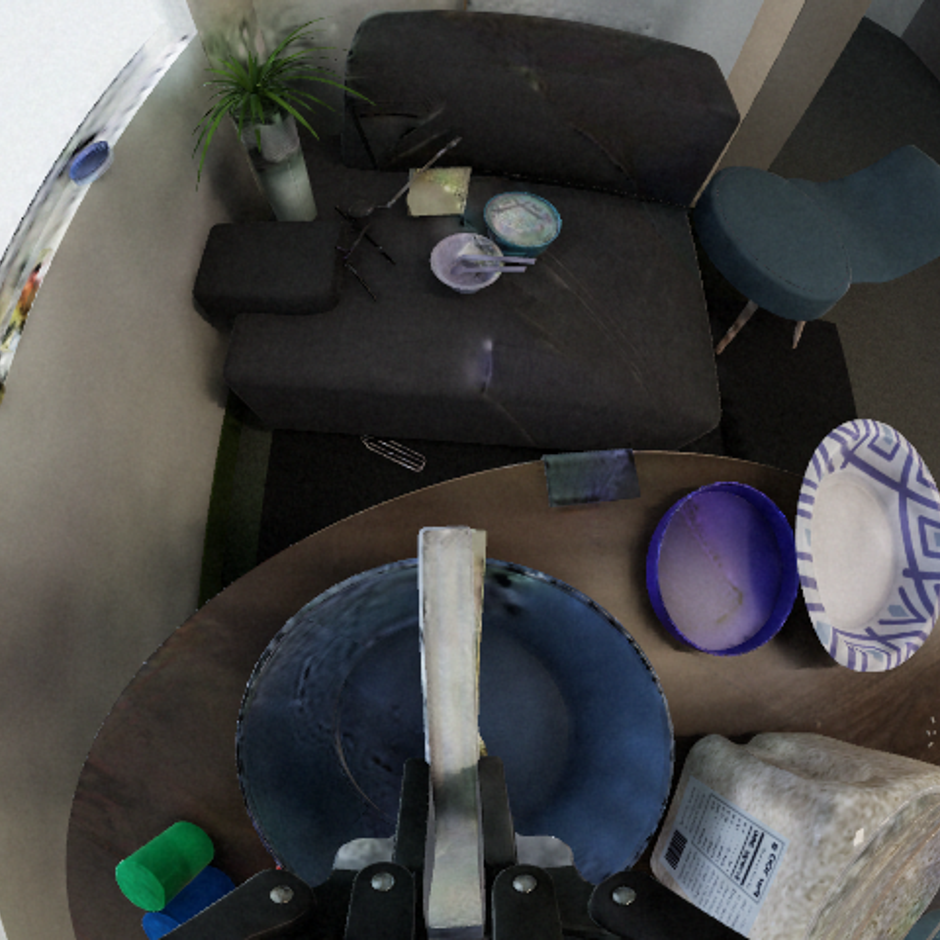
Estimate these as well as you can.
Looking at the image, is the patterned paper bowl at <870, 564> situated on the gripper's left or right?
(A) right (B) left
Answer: (A)
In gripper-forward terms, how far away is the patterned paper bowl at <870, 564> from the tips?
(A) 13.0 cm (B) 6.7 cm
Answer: (A)
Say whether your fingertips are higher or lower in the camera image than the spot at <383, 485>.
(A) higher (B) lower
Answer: (B)
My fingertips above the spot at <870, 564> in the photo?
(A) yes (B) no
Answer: (B)
